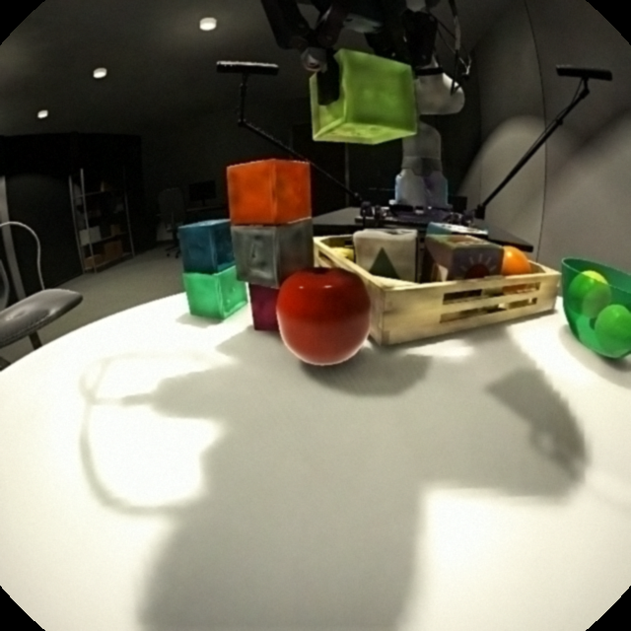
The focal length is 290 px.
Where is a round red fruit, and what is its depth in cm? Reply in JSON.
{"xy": [308, 306], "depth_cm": 19.2}
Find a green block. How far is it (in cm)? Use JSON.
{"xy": [203, 303], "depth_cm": 31.4}
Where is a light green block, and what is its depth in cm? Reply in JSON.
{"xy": [385, 88], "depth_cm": 13.8}
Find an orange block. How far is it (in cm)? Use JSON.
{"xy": [281, 181], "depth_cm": 21.7}
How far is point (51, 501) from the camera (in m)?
0.091
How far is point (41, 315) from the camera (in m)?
0.725
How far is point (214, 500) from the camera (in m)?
0.118
